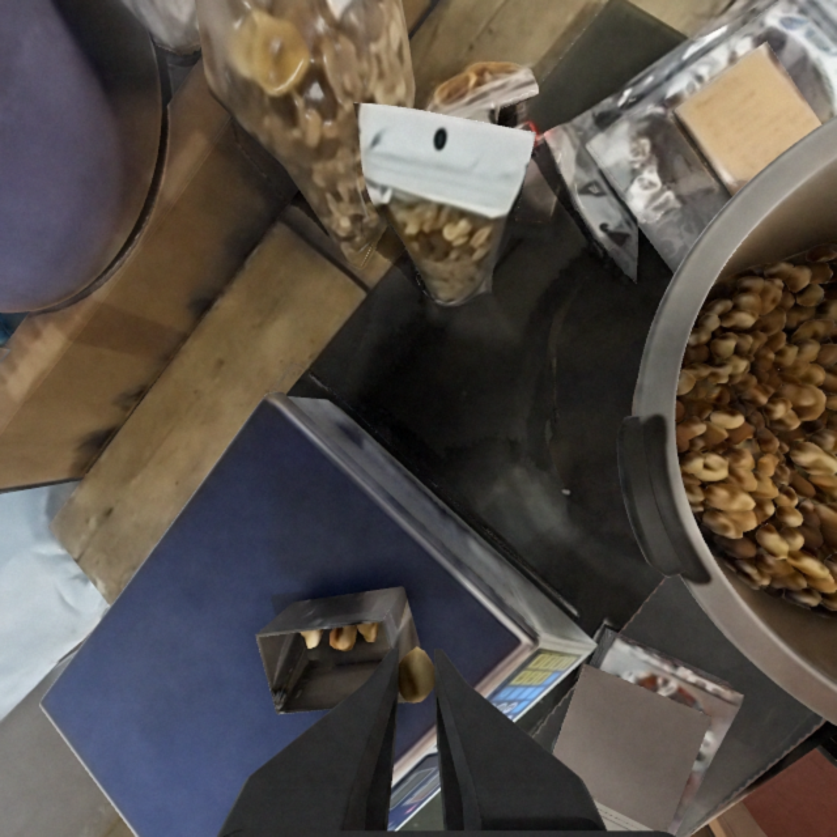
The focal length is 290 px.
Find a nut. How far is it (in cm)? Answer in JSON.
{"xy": [416, 674], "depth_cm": 10.8}
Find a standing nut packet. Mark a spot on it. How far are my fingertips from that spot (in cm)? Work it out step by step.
Where the fingertips would meet: pixel (416, 663), depth ≈ 11.6 cm
Standing nut packet: pixel (463, 171), depth ≈ 16.7 cm
Ahead = object depth - fingertip depth = 16.7 - 11.6 = 5.1 cm
Right of the fingertips ≈ 2.6 cm
Down from the fingertips ≈ -23.8 cm
Total distance = √(ahead² + right² + down²) = √(5.1² + 2.6² + (-23.8)²) = 24.5 cm
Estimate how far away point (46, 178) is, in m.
0.183
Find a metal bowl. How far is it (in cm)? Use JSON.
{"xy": [755, 215], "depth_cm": 13.1}
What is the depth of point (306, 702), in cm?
16.2
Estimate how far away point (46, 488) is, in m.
0.432
